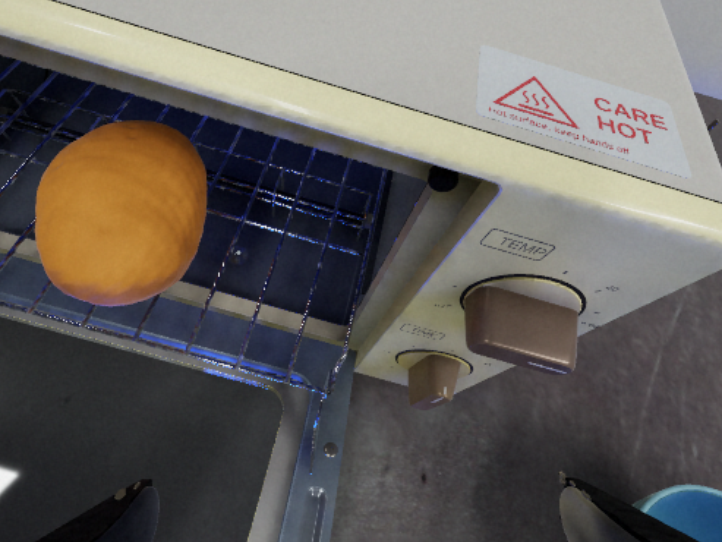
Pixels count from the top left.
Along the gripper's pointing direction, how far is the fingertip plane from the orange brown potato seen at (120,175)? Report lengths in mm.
72 mm

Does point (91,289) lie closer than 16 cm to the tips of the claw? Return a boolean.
True

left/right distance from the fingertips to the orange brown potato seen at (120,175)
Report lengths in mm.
86 mm to the left

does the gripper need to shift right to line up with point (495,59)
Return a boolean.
True

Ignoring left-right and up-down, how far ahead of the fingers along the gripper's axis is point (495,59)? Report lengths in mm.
34 mm

